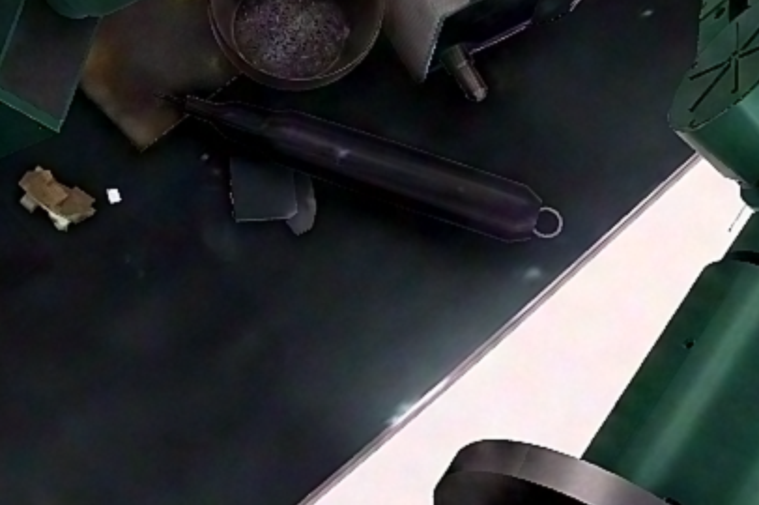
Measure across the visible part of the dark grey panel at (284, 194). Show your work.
True size ≈ 4.5 cm
Edges: (232, 194), (314, 194)
Size in pixels = 314 − 232 = 82 px
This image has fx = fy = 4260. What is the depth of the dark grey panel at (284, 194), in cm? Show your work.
Distance from the camera = focal length × true size / size in pixels = 4260 × 4.5 / 82 = 233.8 cm
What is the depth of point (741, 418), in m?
1.612
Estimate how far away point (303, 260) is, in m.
2.313
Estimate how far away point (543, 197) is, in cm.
234.4
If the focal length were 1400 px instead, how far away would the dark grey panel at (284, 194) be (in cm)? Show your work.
Distance from the camera = focal length × true size / size in pixels = 1400 × 4.5 / 82 = 76.8 cm
